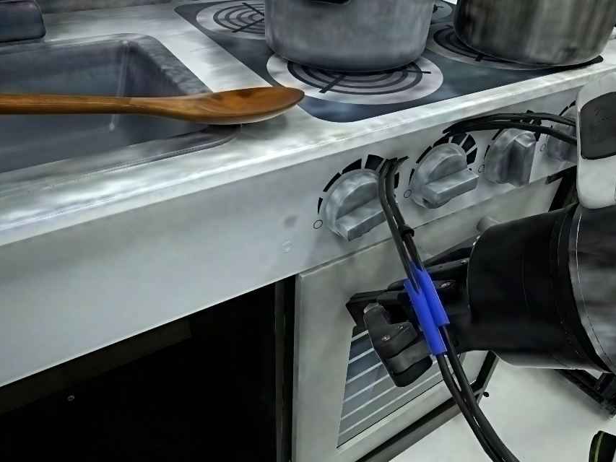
Seen from the camera, of the spot at (318, 166) and the spot at (308, 60) the further one is the spot at (308, 60).
The hob knob at (444, 169) appears at a camera distance of 12.3 inches.
The distance from the camera to the spot at (40, 182) is 7.9 inches.
The nearer to the camera, of the spot at (16, 329) and the spot at (299, 40), is the spot at (16, 329).
Measured from the camera, the spot at (417, 261) is 8.4 inches away.
